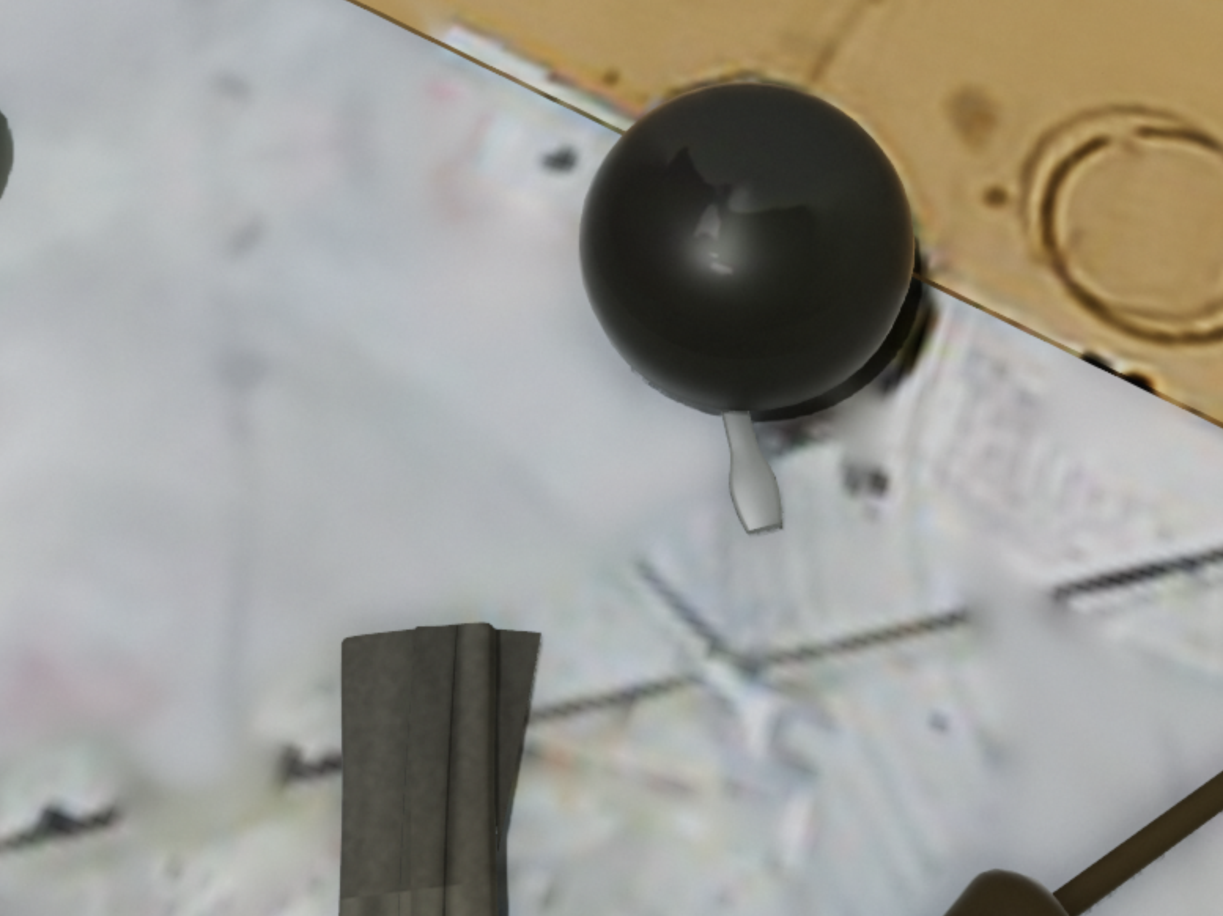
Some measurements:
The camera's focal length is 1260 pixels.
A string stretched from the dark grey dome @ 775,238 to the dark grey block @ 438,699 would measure 118 millimetres.
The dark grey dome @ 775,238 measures 76 millimetres across.
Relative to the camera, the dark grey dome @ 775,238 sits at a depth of 269 millimetres.
